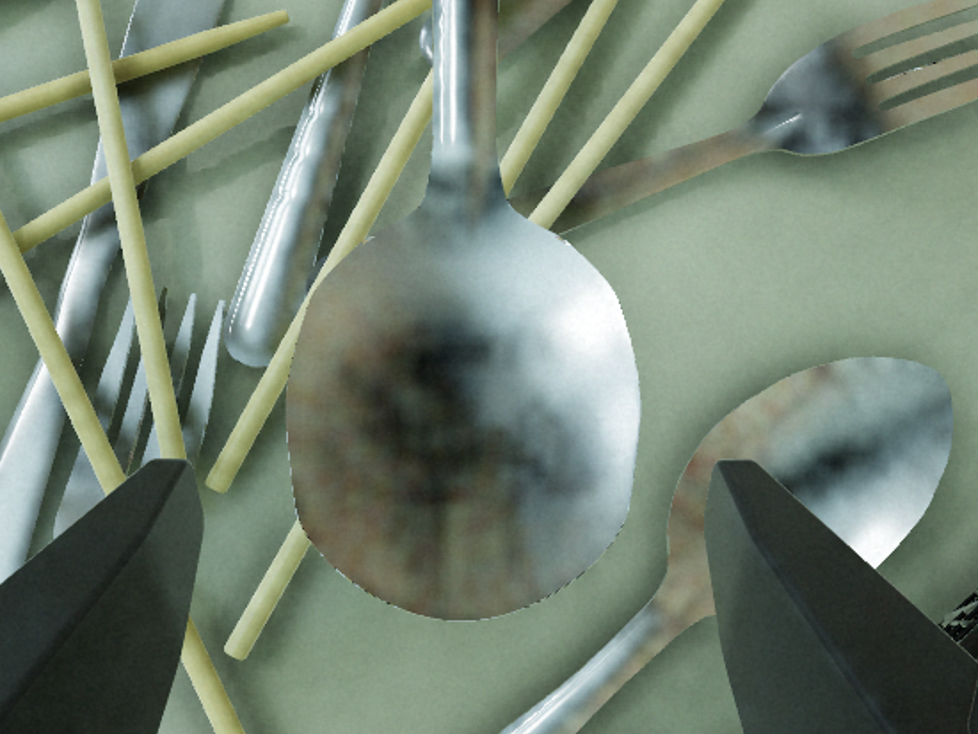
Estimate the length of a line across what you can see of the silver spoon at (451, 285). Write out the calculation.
True size ≈ 3.7 cm
Endpoints: (318, 285), (609, 285)
Apparent size = 609 - 318 = 291 px
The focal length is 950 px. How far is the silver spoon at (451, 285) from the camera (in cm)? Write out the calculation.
Depth = focal length × true size / apparent size = 950 × 3.7 / 291 = 12.1 cm
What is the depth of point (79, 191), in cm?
21.8
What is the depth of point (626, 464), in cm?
11.1
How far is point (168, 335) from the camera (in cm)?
21.1
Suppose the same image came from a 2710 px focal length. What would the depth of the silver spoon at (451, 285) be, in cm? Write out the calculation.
Depth = focal length × true size / apparent size = 2710 × 3.7 / 291 = 34.5 cm
